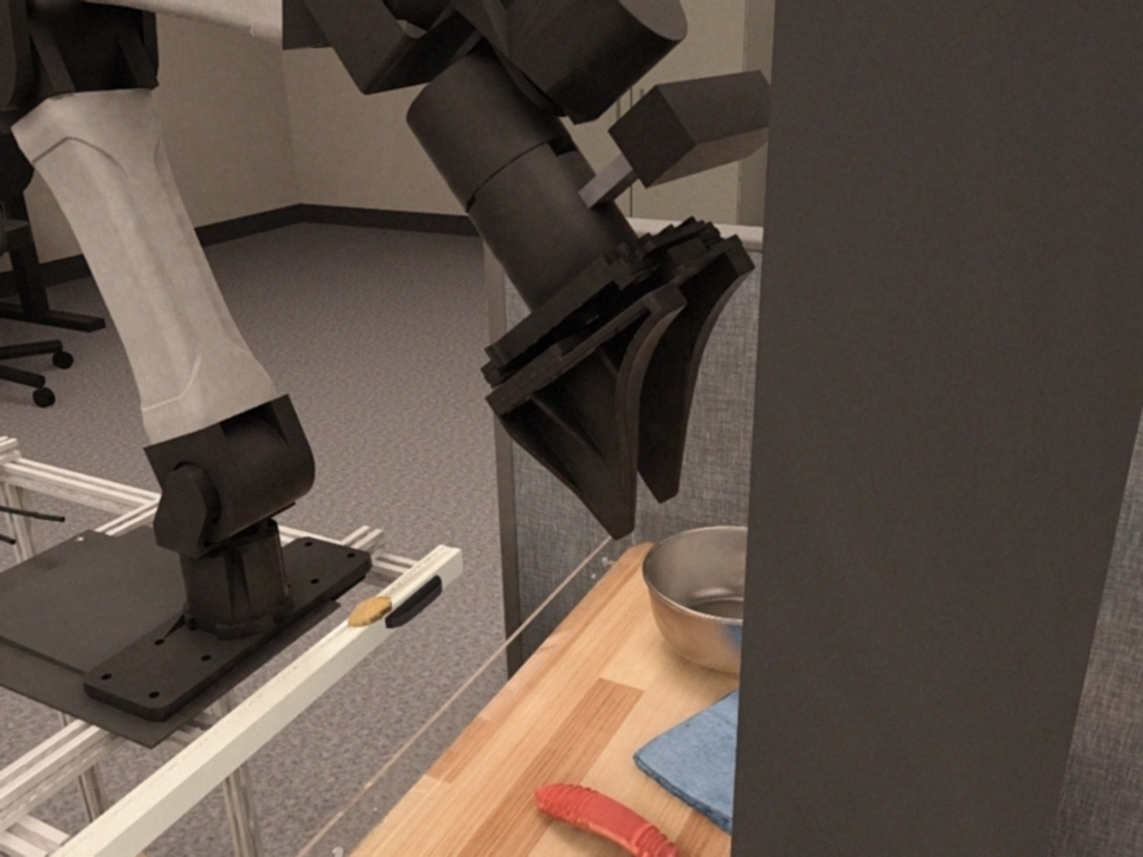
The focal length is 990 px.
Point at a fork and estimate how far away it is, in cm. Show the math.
Location: (612, 822)
Edge pixels: (538, 787), (679, 852)
Apparent size = √((679 - 538)² + (852 - 787)²) = 155 px
True size ≈ 8.1 cm
Depth = focal length · true size / apparent size = 990 · 8.1 / 155 = 51.7 cm
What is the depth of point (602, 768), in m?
0.536
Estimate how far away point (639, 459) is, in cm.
47.5
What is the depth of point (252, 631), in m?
0.626
